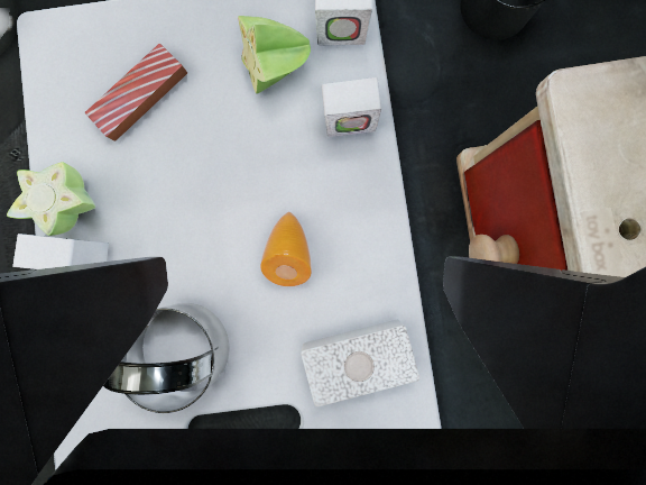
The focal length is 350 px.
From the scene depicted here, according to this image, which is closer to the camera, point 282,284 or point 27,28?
point 282,284

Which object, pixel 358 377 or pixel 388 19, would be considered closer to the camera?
pixel 358 377

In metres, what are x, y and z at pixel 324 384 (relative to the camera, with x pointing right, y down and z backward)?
(0.001, 0.092, -0.225)

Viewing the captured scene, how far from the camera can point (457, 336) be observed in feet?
0.829

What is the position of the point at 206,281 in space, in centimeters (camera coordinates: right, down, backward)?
(-8.5, 2.8, -25.3)

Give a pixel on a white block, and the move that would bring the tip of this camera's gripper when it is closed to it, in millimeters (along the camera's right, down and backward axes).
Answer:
(379, 347), offset (42, 58, -117)

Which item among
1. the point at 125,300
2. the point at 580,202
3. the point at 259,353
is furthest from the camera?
the point at 259,353

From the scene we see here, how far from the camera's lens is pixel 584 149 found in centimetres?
15.0

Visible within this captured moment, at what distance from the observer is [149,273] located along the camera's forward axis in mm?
97

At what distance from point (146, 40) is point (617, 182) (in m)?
0.312

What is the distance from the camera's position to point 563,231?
15.4 cm

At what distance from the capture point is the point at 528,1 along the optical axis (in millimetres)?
265

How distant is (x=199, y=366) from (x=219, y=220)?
0.338 ft

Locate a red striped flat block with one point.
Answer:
(151, 89)

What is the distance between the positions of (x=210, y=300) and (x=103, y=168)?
0.417ft

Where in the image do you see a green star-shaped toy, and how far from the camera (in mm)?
[43, 203], 225 mm

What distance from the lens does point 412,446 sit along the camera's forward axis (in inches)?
0.81

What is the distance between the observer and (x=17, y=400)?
0.197 feet

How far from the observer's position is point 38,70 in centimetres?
26.5
